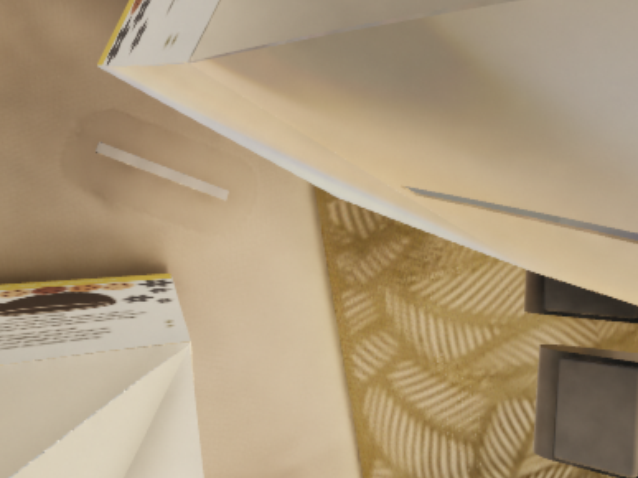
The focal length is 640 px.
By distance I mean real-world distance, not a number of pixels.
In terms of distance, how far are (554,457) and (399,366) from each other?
17.0 centimetres

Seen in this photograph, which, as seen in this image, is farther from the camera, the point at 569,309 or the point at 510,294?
the point at 510,294

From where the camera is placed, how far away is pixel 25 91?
0.863 ft

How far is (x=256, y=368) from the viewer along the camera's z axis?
31.4cm

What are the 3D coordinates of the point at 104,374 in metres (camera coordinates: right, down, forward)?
(-0.062, 0.039, 0.183)

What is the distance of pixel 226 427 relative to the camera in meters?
0.32

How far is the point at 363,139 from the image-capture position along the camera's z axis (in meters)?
0.11

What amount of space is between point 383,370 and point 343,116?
9.85 inches

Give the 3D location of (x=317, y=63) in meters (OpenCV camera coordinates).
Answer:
(0.000, -0.022, 0.080)

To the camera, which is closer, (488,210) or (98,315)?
(488,210)

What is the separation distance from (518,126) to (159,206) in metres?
0.24

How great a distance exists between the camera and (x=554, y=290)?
0.559 feet

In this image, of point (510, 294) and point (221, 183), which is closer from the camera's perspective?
point (221, 183)

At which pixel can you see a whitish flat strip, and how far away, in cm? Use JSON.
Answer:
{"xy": [99, 149], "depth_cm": 27.3}

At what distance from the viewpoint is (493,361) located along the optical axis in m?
0.35

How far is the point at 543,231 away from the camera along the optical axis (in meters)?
0.11

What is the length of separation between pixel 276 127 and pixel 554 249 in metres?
0.06

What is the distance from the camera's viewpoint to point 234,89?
4.54 inches
